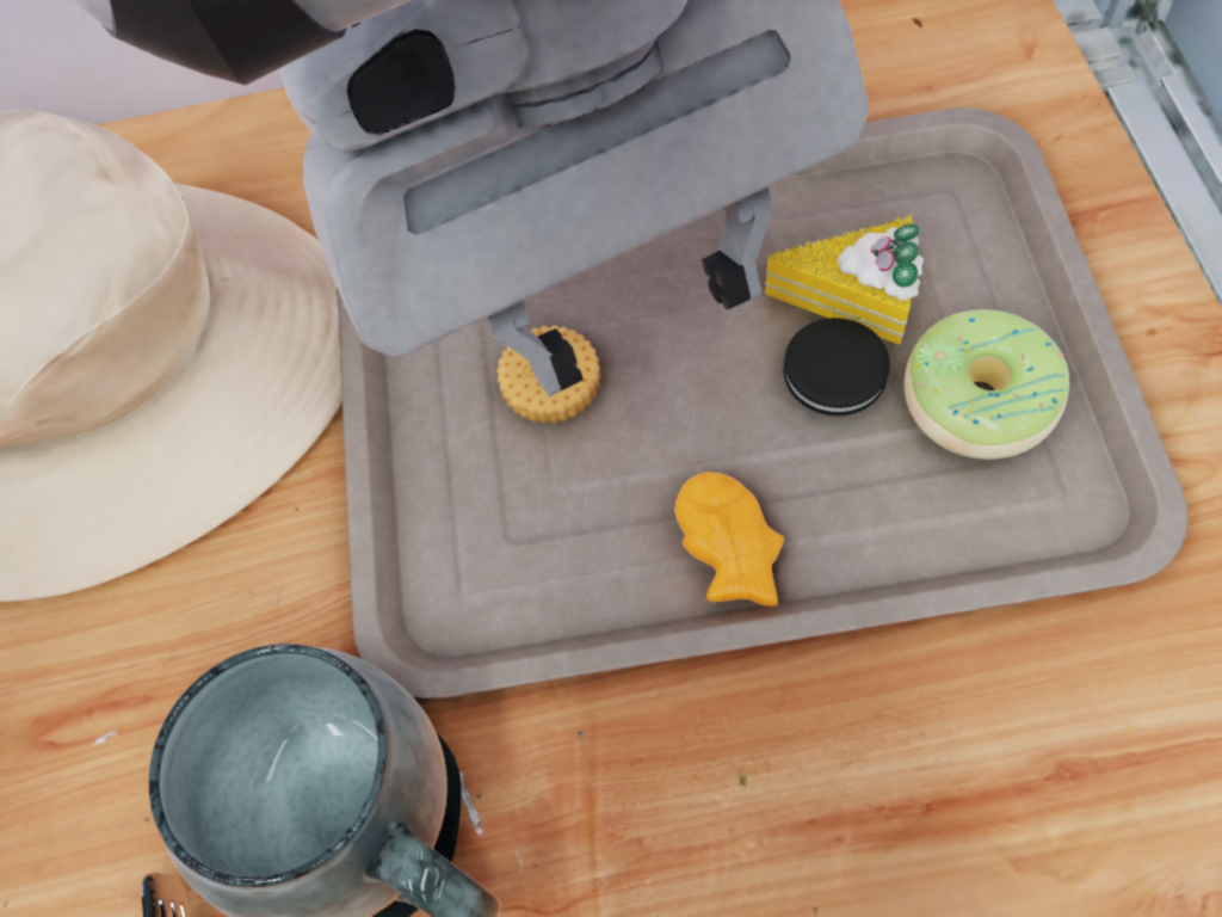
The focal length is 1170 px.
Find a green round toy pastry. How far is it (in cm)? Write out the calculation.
Pixel: (979, 425)
Edges: (909, 358), (1064, 410)
Span in the image = √((1064 - 909)² + (410 - 358)²) = 163 px
True span ≈ 6.8 cm
Depth = focal length · true span / span in the image = 1170 · 6.8 / 163 = 48.8 cm
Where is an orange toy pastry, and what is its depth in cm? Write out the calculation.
Pixel: (734, 541)
Edges: (723, 601), (732, 478)
Span in the image = √((732 - 723)² + (601 - 478)²) = 123 px
True span ≈ 5.3 cm
Depth = focal length · true span / span in the image = 1170 · 5.3 / 123 = 50.4 cm
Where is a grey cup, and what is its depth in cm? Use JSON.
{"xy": [281, 820], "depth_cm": 45.5}
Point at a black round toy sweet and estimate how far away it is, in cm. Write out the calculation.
Pixel: (816, 365)
Edges: (782, 366), (889, 366)
Span in the image = 889 - 782 = 107 px
True span ≈ 4.8 cm
Depth = focal length · true span / span in the image = 1170 · 4.8 / 107 = 52.5 cm
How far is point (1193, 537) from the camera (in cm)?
49.0
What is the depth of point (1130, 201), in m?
0.571
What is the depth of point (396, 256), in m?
0.379
